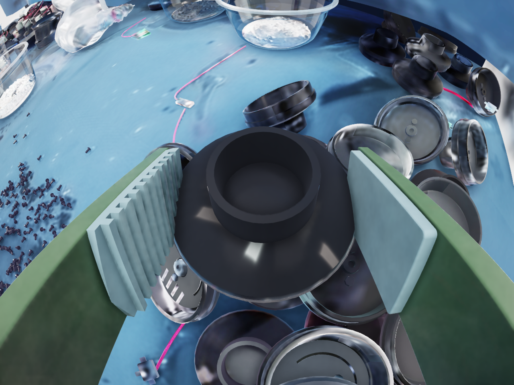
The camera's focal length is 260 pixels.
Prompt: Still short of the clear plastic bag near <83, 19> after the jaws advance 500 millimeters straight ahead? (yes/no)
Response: No.

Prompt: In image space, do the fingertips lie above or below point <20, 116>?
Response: Below.

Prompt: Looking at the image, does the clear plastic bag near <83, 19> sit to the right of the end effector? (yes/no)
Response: No.

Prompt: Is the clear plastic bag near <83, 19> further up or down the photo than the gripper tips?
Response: Up.

